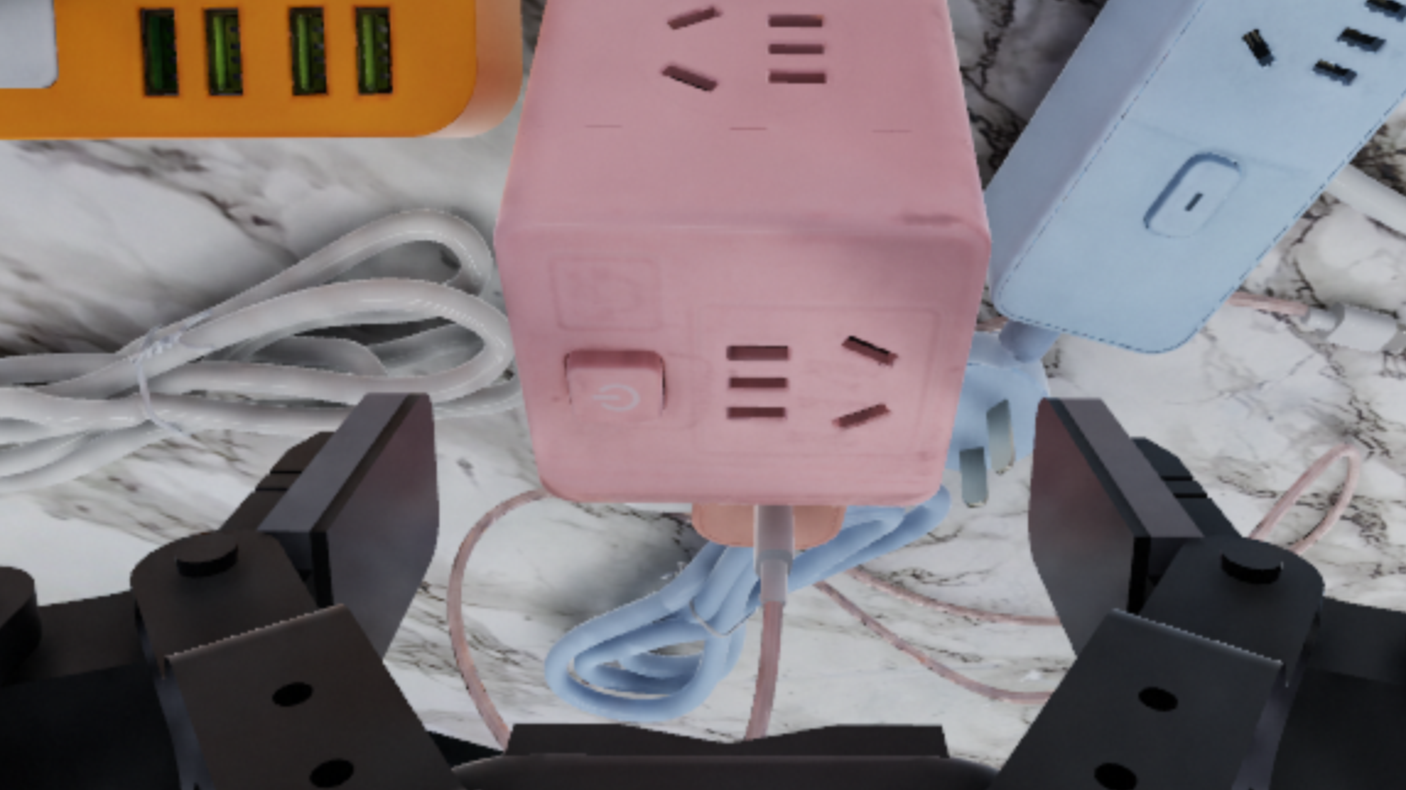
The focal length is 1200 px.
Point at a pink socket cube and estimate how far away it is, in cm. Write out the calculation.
Location: (769, 278)
Edge pixels: (495, 224), (990, 233)
Apparent size = √((990 - 495)² + (233 - 224)²) = 495 px
Real size ≈ 5.8 cm
Distance = focal length · real size / apparent size = 1200 · 5.8 / 495 = 14.1 cm
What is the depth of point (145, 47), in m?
0.18
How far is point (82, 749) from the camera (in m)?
0.10
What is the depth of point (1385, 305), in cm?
28.5
